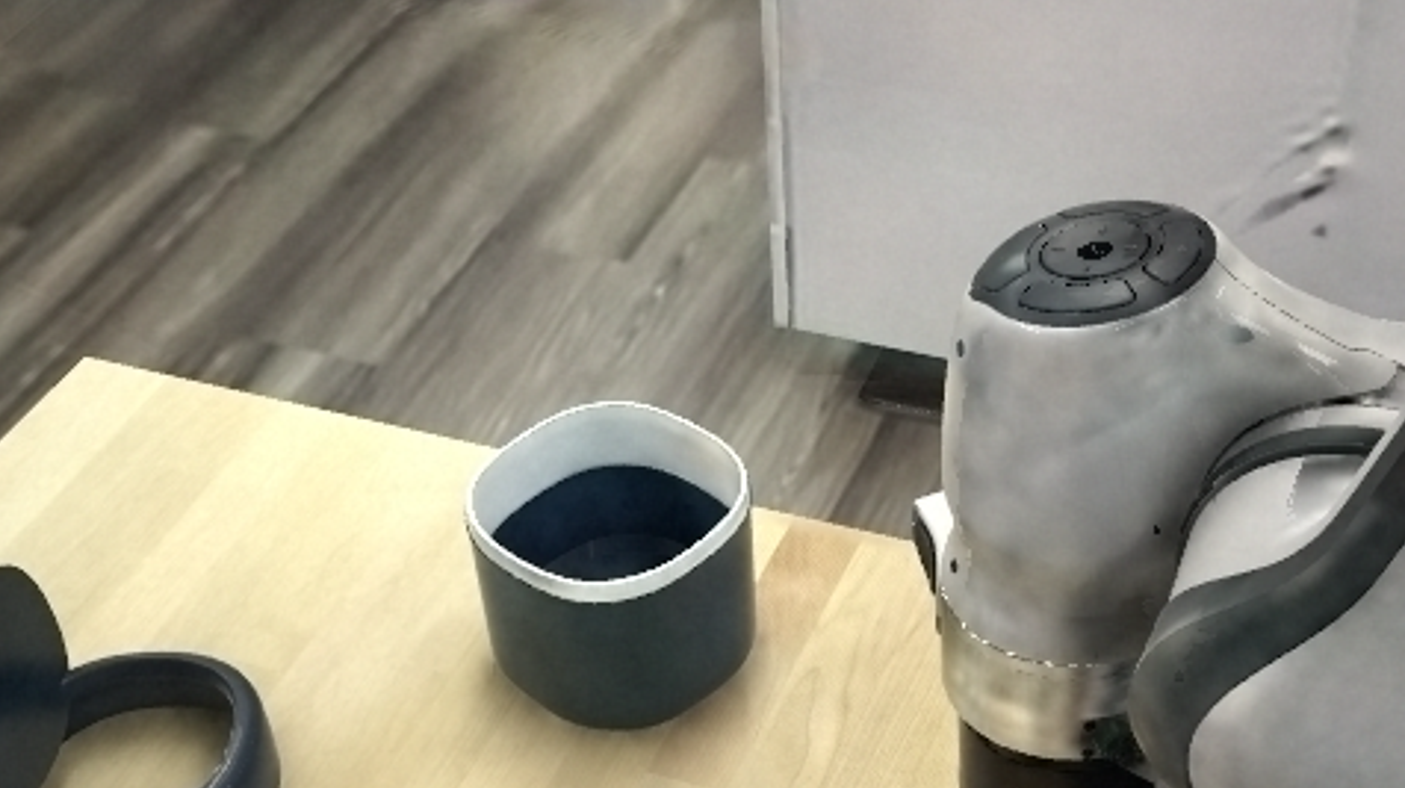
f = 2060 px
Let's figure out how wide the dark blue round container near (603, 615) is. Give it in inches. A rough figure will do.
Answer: 5 inches
